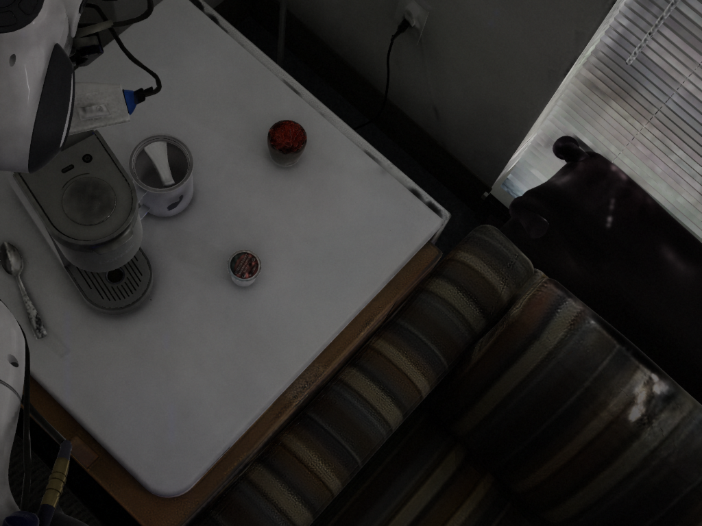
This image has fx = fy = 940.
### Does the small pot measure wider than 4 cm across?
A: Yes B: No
A

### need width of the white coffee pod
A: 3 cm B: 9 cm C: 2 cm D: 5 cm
D

